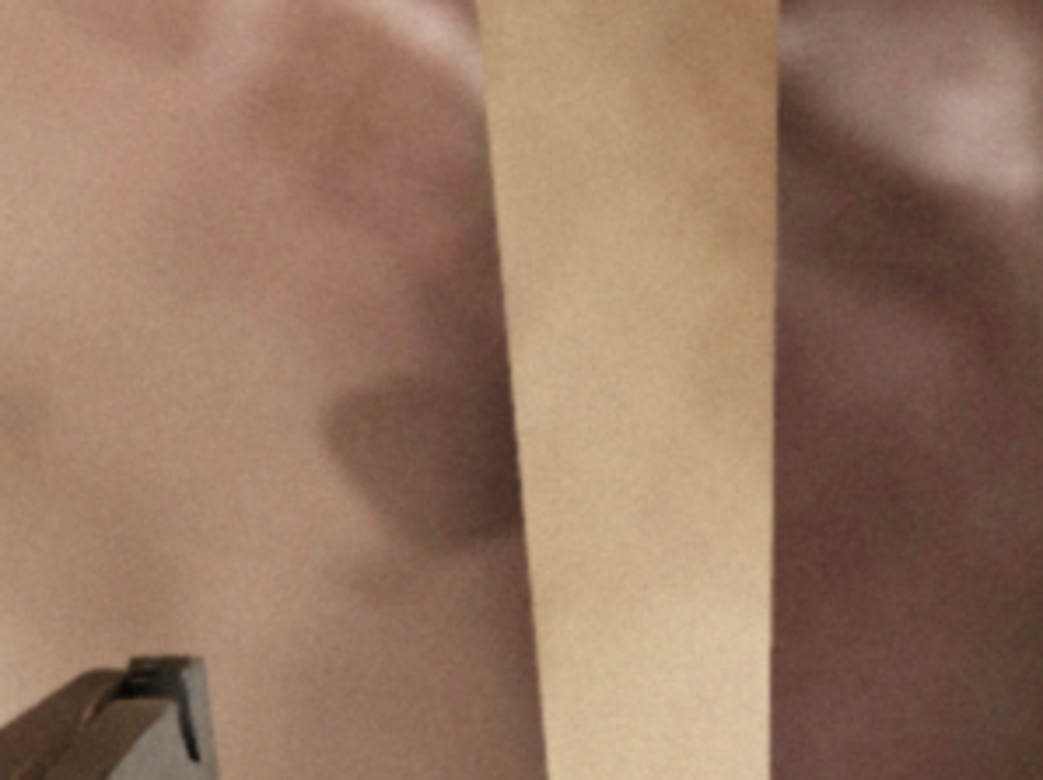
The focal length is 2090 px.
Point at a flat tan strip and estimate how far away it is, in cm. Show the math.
Position in the image: (607, 124)
Opposite edges: (518, 452), (772, 452)
Size in the image = 772 − 518 = 254 px
Actual size ≈ 1.1 cm
Depth = focal length × actual size ÷ size in the image = 2090 × 1.1 ÷ 254 = 9.1 cm
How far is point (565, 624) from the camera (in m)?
0.093
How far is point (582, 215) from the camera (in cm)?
8.6
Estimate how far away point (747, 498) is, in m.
0.091
